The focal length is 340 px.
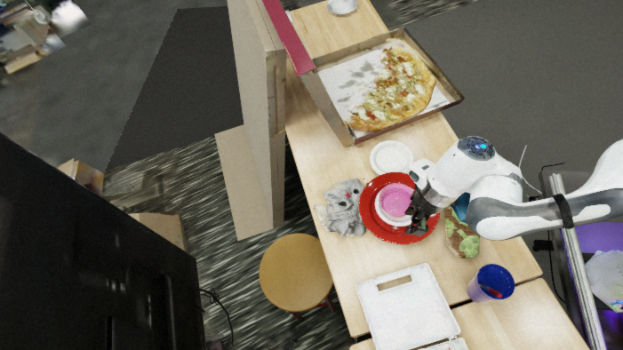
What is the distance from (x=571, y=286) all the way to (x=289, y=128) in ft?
3.63

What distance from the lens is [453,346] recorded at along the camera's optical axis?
913 mm

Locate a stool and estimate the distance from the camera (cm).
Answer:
(292, 286), 139.5 cm

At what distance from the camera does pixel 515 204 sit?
2.136 ft

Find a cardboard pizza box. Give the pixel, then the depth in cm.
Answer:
(319, 97), 99.6 cm

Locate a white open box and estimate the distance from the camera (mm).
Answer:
[403,330], 967 mm

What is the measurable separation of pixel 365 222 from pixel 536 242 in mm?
1304

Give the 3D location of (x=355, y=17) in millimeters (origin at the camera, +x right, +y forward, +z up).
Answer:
(211, 1661, 768)

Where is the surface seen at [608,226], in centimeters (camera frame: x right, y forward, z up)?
(101.0, 118.1, -17.3)

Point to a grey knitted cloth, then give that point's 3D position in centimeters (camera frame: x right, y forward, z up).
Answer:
(338,218), at (9.0, 115.9, -14.5)

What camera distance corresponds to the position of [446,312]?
0.98m

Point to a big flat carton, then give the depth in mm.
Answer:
(254, 46), 1235 mm

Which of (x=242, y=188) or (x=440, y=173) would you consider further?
(x=242, y=188)

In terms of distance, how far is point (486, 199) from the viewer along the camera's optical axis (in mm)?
677

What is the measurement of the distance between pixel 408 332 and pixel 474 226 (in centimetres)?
43.8

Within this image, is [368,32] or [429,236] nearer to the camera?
[429,236]

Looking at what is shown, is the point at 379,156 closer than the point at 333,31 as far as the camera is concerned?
Yes

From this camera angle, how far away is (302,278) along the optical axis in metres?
1.41

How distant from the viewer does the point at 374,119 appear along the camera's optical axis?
1.32 meters

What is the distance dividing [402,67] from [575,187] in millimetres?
789

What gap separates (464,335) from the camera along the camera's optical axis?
956 mm

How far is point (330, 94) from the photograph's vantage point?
1.43 meters
